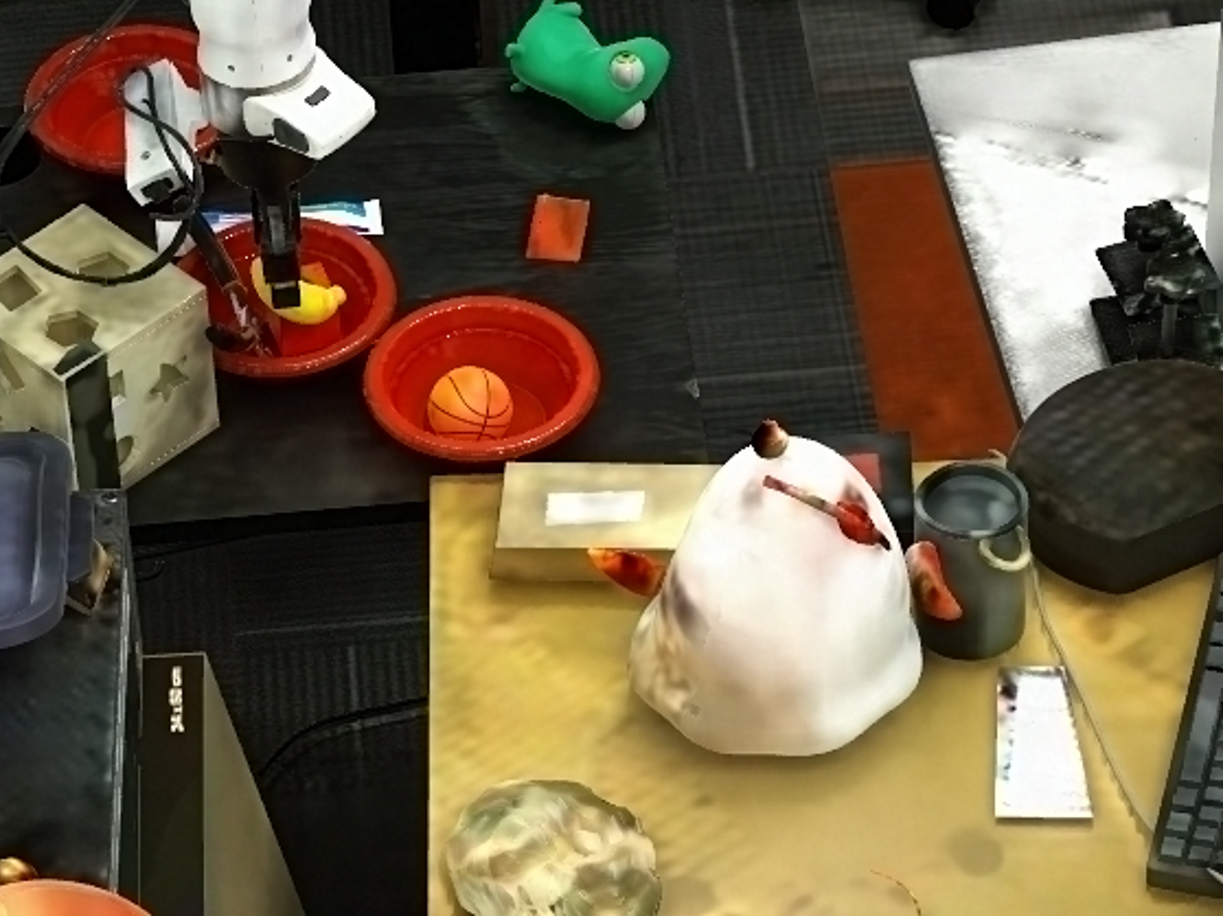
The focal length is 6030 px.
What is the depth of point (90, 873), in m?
4.090
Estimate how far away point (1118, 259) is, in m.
4.661
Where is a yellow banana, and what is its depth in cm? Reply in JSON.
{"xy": [307, 314], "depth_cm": 450.1}
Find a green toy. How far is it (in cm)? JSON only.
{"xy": [630, 69], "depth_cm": 473.0}
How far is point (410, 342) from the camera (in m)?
4.536
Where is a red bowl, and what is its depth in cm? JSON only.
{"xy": [509, 349], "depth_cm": 455.1}
